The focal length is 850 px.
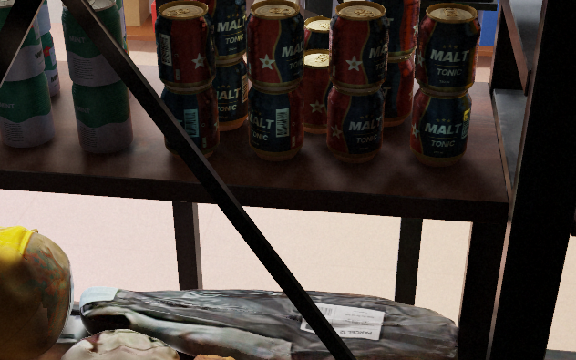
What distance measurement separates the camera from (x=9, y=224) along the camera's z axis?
2.668 m

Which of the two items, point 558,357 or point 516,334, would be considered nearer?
point 516,334

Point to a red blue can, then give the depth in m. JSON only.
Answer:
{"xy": [355, 114], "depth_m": 0.944}

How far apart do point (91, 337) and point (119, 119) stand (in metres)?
0.535

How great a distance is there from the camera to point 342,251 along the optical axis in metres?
2.547

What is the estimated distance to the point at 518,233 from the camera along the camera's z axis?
90.1cm

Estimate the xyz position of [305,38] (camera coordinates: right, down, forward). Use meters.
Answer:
(0.023, -0.185, 1.112)

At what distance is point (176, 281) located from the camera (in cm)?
242.2

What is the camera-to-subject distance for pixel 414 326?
4.544ft

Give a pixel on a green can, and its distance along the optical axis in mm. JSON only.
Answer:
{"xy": [91, 113], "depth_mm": 976}

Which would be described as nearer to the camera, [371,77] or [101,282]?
[371,77]

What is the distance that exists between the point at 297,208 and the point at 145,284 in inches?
60.55

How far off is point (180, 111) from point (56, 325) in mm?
607

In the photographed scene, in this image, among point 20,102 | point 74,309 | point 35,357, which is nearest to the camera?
point 20,102

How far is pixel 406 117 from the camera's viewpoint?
1.059 metres

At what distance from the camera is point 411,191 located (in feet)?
3.065

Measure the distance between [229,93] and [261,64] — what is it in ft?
0.361

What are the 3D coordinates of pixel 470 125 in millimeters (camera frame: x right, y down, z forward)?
(229, -69, 1069)

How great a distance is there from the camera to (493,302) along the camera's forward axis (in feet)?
4.377
